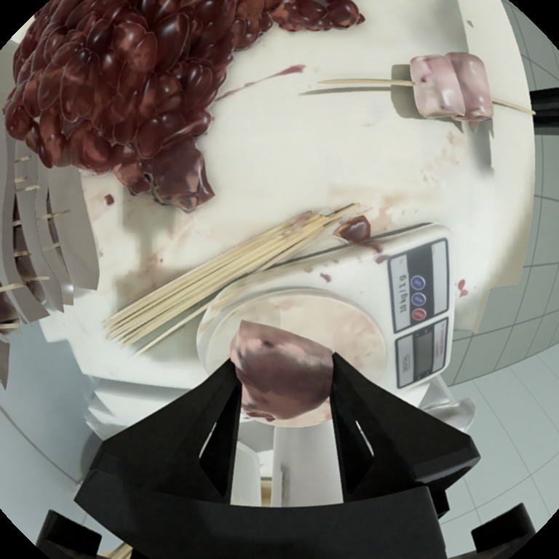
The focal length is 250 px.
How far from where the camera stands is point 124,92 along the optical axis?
0.099 m

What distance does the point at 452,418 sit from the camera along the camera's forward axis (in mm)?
240

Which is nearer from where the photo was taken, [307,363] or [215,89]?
[307,363]

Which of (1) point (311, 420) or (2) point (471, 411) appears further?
(2) point (471, 411)

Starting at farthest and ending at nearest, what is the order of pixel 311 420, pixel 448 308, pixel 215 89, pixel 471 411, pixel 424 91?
pixel 471 411
pixel 311 420
pixel 448 308
pixel 215 89
pixel 424 91

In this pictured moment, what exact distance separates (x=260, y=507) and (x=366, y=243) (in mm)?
171

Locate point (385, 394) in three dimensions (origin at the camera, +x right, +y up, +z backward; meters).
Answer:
(0.031, -0.034, -0.064)

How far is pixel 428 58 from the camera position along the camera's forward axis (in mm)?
98

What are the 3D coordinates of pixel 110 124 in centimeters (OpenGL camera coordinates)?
(-11.4, 10.4, -11.8)

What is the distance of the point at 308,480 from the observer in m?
0.177

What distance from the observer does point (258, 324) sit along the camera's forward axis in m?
0.100

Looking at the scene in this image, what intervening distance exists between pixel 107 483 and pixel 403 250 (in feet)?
0.623

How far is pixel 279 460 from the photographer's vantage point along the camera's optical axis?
0.212 m

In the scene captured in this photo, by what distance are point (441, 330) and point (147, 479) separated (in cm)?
23.8

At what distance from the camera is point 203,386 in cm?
7.4

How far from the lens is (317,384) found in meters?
0.094

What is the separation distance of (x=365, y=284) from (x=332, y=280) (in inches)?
0.98
